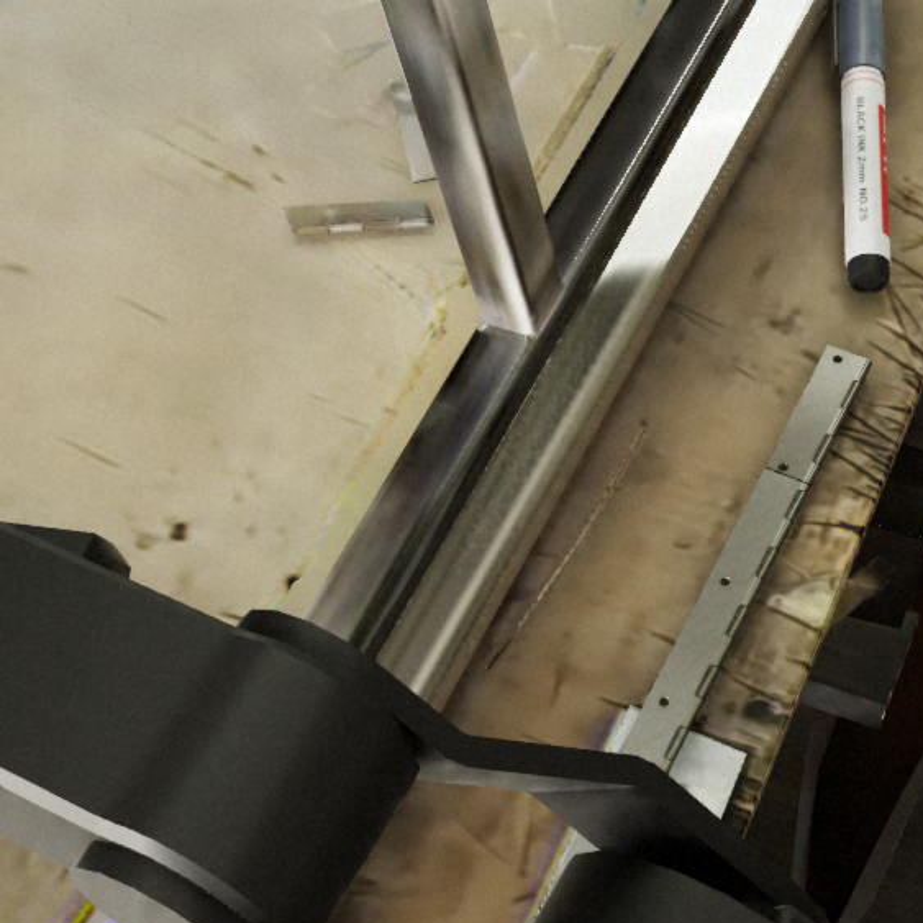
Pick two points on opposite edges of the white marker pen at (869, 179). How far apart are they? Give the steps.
True size: about 1.6 cm
Edges: (844, 180), (888, 179)
Size in pixels = sqrt((888 - 844)^2 + (180 - 179)^2) = 44 px
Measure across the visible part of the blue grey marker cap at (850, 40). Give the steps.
True size: about 2.0 cm
Edges: (831, 41), (883, 39)
Size in pixels = sqrt((883 - 831)^2 + (41 - 39)^2) = 52 px
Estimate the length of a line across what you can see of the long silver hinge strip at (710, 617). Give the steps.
True size: about 1.8 cm
Edges: (691, 608), (739, 631)
Size in pixels = sqrt((739 - 691)^2 + (631 - 608)^2) = 53 px
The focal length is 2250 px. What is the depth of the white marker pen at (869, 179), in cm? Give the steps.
Depth = focal length * true size / size in pixels = 2250 * 1.6 / 44 = 81.8 cm
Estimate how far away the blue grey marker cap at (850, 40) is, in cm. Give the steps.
Depth = focal length * true size / size in pixels = 2250 * 2.0 / 52 = 86.5 cm
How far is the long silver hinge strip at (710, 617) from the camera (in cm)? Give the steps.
Depth = focal length * true size / size in pixels = 2250 * 1.8 / 53 = 76.4 cm
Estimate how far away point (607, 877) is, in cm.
37.4
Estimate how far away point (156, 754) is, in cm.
33.6
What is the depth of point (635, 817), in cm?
37.9
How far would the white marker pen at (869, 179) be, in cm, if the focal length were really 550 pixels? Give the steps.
Depth = focal length * true size / size in pixels = 550 * 1.6 / 44 = 20.0 cm
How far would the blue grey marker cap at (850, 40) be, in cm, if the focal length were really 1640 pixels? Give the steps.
Depth = focal length * true size / size in pixels = 1640 * 2.0 / 52 = 63.1 cm
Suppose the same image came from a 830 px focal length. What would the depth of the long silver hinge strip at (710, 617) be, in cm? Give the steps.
Depth = focal length * true size / size in pixels = 830 * 1.8 / 53 = 28.2 cm
